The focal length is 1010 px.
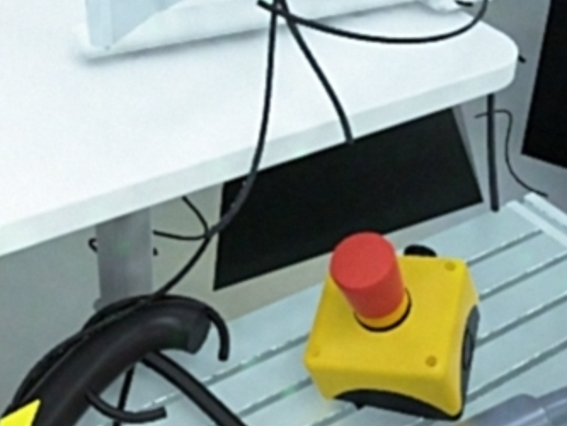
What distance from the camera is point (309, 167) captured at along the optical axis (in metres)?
0.785

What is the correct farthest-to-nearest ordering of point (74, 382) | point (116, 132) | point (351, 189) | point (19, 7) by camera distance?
point (351, 189)
point (19, 7)
point (116, 132)
point (74, 382)

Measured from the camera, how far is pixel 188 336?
550 millimetres

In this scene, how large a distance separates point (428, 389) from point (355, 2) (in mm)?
314

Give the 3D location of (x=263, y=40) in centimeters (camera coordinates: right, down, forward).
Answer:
(-1.4, -11.8, 68.2)

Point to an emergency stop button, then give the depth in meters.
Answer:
[397,358], 0.509 meters

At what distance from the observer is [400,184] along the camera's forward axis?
77.0 cm

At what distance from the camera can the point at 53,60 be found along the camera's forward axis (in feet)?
2.113

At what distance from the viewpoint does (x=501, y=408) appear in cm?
50.9

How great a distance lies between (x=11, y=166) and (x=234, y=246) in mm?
197

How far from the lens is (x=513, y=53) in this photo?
0.684 meters

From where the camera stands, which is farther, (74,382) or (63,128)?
(63,128)

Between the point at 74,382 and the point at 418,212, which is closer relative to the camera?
the point at 74,382

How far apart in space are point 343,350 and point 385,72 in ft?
0.692

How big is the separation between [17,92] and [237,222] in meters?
0.186

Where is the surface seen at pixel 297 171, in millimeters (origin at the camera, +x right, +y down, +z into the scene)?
(11, -33, 780)

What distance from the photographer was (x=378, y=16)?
2.376 feet

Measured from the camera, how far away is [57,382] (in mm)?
508
